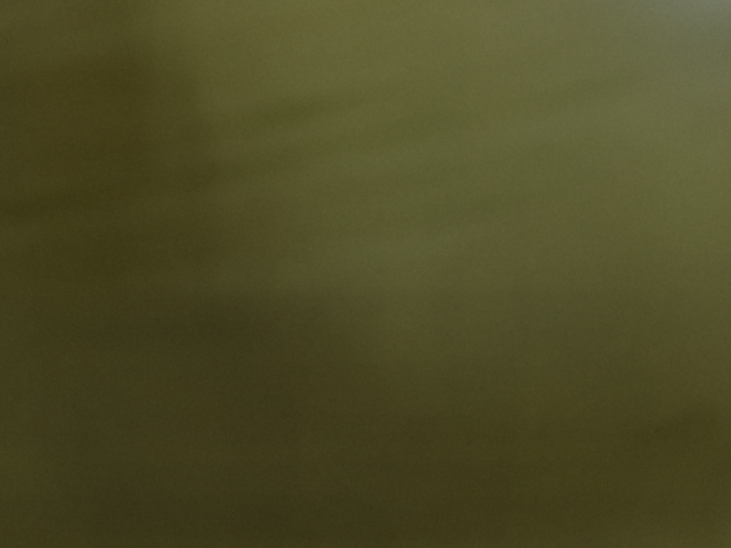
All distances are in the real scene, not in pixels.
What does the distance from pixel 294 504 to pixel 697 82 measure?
6.1cm

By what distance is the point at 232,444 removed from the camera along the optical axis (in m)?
0.141

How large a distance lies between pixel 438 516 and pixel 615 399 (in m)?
0.023

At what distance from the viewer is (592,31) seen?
124 millimetres

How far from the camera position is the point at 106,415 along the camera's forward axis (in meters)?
0.140

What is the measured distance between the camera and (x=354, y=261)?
5.23 inches

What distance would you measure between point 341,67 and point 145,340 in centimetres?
3.5

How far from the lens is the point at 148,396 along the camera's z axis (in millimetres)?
139

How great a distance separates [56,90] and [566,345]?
0.057 meters

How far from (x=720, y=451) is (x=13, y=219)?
7.7 centimetres

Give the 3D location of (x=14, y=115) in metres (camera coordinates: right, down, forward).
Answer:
(-0.034, -0.015, 0.129)

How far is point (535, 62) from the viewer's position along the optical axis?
0.125m

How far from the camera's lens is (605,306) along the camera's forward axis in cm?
13.4

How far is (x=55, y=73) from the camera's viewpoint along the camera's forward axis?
0.127 metres

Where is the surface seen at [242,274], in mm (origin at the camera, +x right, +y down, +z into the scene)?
(-12, 0, 134)

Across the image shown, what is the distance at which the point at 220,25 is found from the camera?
12.5cm

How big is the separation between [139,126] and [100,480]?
0.039m

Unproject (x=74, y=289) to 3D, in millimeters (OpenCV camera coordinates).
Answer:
(-29, 1, 135)
